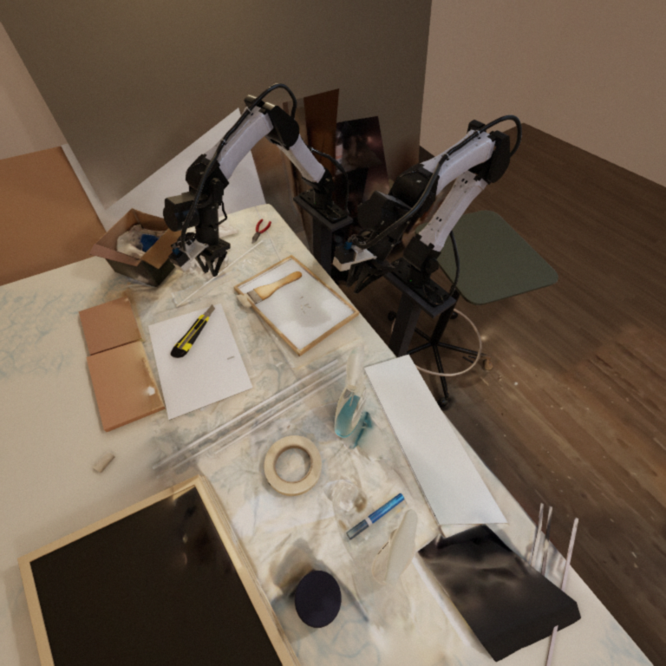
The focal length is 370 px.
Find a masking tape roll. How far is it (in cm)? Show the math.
Position in the image: (295, 443)
Opposite edges: (292, 435), (292, 495)
Apparent size = 495 − 435 = 60 px
Physical size ≈ 12.3 cm
Distance from the camera = focal length × physical size / apparent size = 370 × 12.3 / 60 = 75.8 cm
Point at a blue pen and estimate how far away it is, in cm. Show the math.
Position in the image: (388, 506)
Opposite edges: (347, 537), (403, 495)
Apparent size = √((403 − 347)² + (537 − 495)²) = 70 px
Physical size ≈ 13.4 cm
Distance from the camera = focal length × physical size / apparent size = 370 × 13.4 / 70 = 70.8 cm
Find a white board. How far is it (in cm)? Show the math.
Position in the image: (426, 431)
Opposite edges: (379, 363), (473, 523)
Apparent size = √((473 − 379)² + (523 − 363)²) = 186 px
Physical size ≈ 39.5 cm
Distance from the camera = focal length × physical size / apparent size = 370 × 39.5 / 186 = 78.6 cm
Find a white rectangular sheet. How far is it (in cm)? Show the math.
Position in the image: (188, 389)
Opposite edges: (158, 373), (235, 344)
Apparent size = √((235 − 158)² + (373 − 344)²) = 82 px
Physical size ≈ 19.5 cm
Distance from the camera = focal length × physical size / apparent size = 370 × 19.5 / 82 = 88.0 cm
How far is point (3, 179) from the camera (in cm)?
136.9
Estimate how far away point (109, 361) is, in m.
0.915
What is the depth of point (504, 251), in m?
1.409
